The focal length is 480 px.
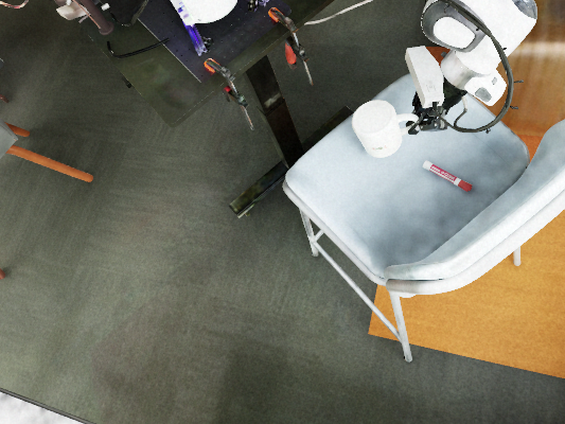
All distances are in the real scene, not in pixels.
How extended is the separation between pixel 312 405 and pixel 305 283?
0.408m

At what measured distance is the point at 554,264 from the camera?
5.094 ft

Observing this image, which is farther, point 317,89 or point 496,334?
point 317,89

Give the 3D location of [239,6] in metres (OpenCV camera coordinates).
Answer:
(-0.118, -0.555, 1.283)

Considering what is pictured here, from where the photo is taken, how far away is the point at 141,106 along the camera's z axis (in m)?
2.274

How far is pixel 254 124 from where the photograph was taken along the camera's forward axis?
206.7 centimetres

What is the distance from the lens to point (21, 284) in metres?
2.012

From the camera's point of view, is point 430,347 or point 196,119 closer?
point 430,347

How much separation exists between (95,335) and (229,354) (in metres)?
0.561

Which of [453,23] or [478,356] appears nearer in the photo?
[453,23]

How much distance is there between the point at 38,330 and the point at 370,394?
4.359 ft

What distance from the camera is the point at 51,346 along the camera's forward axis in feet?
6.092

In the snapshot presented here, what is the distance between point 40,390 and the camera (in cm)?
178.9

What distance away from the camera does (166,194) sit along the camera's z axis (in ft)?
6.645

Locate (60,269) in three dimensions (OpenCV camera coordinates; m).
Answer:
(-0.944, 0.246, 1.996)

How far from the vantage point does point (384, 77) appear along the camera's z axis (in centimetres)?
200.7

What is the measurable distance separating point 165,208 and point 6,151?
0.643 m
